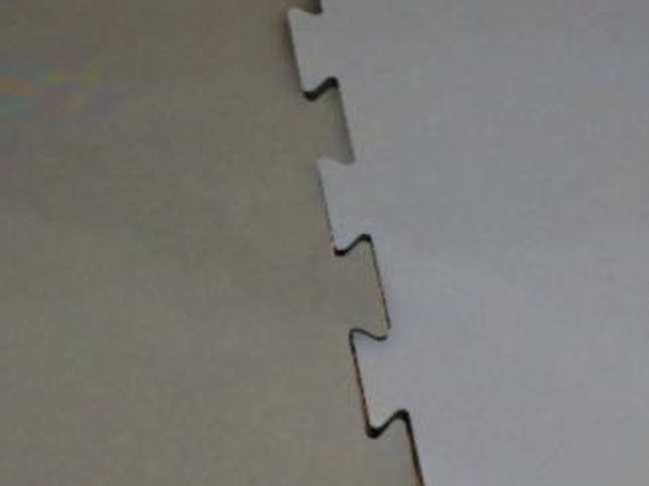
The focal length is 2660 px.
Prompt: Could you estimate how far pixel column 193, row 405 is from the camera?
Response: Roughly 1.34 m.

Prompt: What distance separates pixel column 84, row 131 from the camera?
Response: Looks like 1.47 m.

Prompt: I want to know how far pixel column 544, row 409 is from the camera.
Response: Close to 1.32 m.

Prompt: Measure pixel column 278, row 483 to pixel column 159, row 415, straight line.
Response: 0.07 m

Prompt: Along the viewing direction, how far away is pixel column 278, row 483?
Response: The camera is 1.31 m from pixel column 278, row 483.

